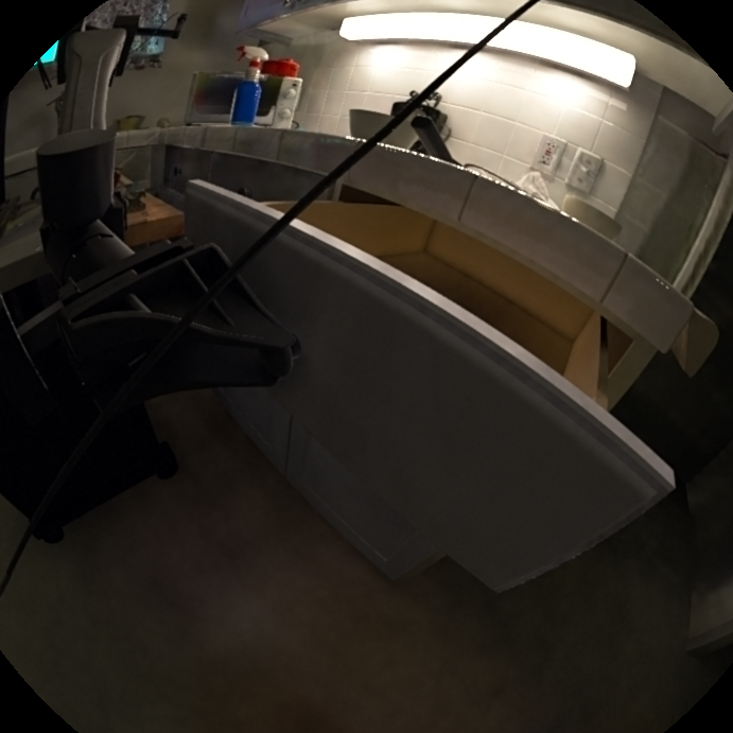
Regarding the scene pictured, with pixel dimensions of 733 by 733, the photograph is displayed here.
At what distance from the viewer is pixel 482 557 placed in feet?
0.503

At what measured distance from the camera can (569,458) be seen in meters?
0.103

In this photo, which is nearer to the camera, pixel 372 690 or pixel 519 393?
pixel 519 393

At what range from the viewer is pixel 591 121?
493mm

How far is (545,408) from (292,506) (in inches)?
36.75

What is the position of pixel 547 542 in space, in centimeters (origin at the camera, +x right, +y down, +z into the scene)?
(8.9, 8.5, 12.0)

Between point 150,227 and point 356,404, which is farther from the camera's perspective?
point 150,227

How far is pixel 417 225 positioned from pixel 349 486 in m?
0.526

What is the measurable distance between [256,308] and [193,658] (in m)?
0.880

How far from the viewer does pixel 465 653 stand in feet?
2.002

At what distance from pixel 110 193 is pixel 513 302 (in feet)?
1.892

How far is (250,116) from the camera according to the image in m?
0.650

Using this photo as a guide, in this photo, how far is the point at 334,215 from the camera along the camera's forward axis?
14.90 inches

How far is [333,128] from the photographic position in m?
1.004

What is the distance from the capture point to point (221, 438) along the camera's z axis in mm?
1001

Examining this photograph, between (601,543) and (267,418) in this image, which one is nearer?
(267,418)

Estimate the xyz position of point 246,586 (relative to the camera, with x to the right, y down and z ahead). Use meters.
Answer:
(-0.324, 0.582, 0.662)
